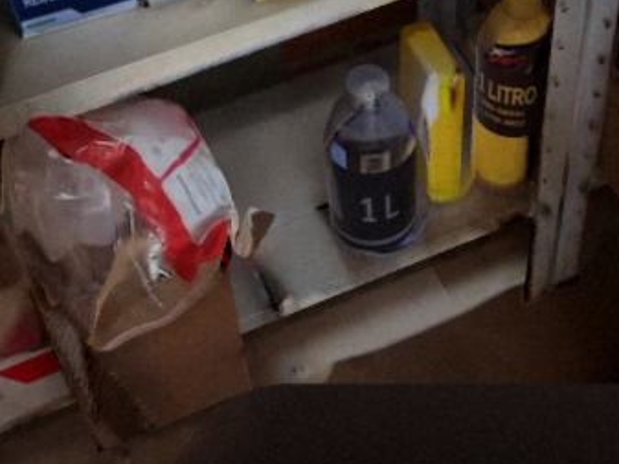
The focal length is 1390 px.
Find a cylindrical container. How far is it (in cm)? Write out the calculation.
Location: (360, 165)
Opposite edges: (326, 171), (416, 171)
Size in pixels = 416 - 326 = 90 px
Real size ≈ 8.6 cm
Depth = focal length * real size / size in pixels = 1390 * 8.6 / 90 = 132.8 cm
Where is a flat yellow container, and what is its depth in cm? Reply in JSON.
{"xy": [423, 68], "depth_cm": 128.8}
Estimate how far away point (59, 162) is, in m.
1.04
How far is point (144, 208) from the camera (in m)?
1.05
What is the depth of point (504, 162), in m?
1.39
